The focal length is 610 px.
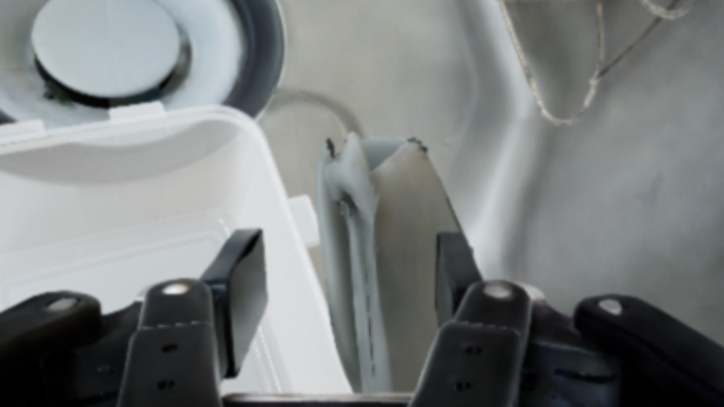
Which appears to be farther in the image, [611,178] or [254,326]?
[611,178]

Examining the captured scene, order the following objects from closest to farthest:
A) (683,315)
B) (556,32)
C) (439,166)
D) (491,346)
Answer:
(491,346), (683,315), (439,166), (556,32)

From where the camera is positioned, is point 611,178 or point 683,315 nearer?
point 683,315

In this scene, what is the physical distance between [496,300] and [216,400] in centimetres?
5.4

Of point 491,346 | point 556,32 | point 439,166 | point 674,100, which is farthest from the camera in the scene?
point 556,32

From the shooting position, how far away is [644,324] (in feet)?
0.320

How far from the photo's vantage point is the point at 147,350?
8.3cm

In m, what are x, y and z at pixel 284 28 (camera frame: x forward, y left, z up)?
(0.357, 0.044, 0.100)

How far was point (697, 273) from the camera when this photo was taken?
19.3 centimetres

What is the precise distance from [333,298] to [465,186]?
163 millimetres

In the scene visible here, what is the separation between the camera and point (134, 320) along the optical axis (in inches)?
4.43

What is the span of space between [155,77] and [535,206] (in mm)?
215

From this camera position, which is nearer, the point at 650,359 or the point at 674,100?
the point at 650,359

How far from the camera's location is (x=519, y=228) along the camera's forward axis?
303mm

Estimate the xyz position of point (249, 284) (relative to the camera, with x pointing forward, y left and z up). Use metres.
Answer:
(0.139, 0.025, -0.018)

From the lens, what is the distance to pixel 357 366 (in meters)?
0.179

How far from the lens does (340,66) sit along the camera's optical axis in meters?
0.353

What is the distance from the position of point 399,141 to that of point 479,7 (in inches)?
9.51

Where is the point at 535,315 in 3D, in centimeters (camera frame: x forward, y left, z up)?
(11.3, -3.2, -2.1)

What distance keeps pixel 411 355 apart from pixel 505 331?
80 mm

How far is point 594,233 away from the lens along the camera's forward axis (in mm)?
243

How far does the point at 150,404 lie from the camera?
0.232ft

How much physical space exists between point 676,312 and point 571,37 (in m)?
0.197
